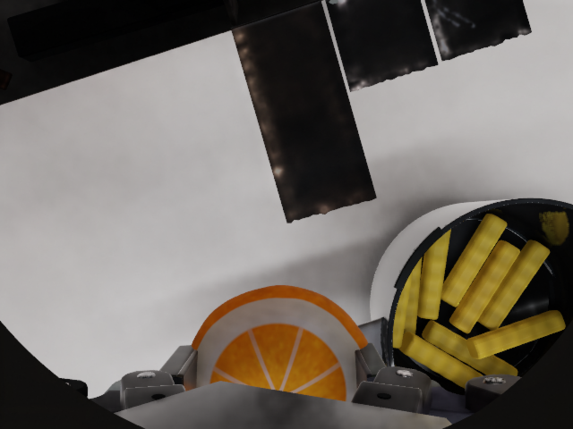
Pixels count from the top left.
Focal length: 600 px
Which is farther from the spot the photo was taken from, the spot at (41, 57) or the spot at (474, 157)? Answer in JSON. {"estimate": "spot at (41, 57)"}
So is the yellow fry at (503, 259) further from the camera than 700 millimetres, would you say? Answer in JSON. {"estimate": false}
What depth would a depth sensor at the camera report for the spot at (466, 337) (millimetres)? Answer in JSON. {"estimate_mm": 322}
Give the depth of the spot at (192, 97) relative to the camera. In millimetres, please. Answer in JSON. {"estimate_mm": 319}
What's the range from the camera to the spot at (467, 173) (millimetres)? Answer in JSON. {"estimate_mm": 321}
